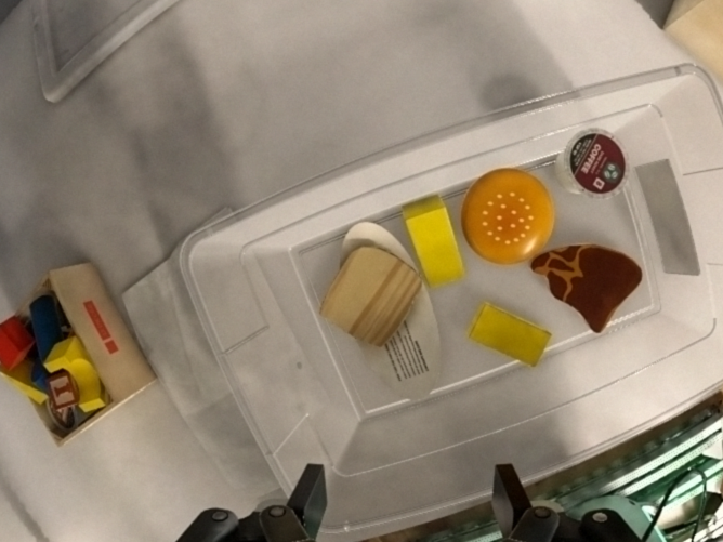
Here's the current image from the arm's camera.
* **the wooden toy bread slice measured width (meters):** 0.060
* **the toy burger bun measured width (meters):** 0.071
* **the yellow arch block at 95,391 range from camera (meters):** 0.281
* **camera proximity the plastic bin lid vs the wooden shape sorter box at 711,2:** wooden shape sorter box
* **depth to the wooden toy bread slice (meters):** 0.309
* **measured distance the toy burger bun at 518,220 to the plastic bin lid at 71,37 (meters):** 0.481
